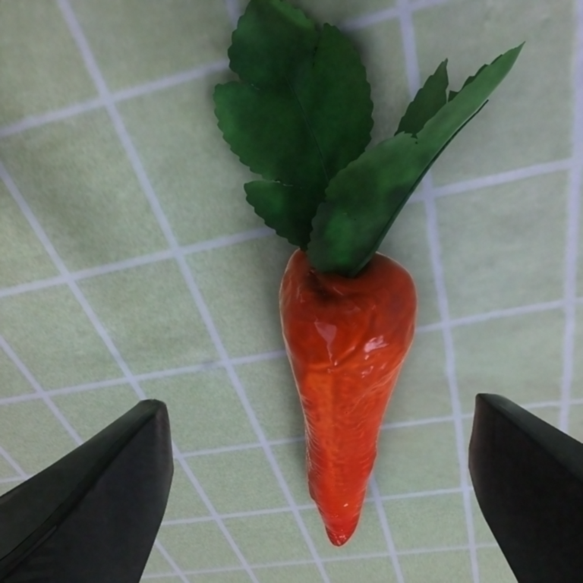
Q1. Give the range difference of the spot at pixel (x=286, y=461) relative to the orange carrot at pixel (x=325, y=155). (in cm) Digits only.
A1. 8.3

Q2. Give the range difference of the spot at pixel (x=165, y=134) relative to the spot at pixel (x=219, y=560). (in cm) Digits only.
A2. -12.4

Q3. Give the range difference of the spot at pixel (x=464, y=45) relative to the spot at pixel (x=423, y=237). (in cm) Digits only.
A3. -2.9

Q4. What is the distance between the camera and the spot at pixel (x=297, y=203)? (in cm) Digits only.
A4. 12.5

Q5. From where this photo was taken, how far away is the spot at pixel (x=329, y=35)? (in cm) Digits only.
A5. 11.1

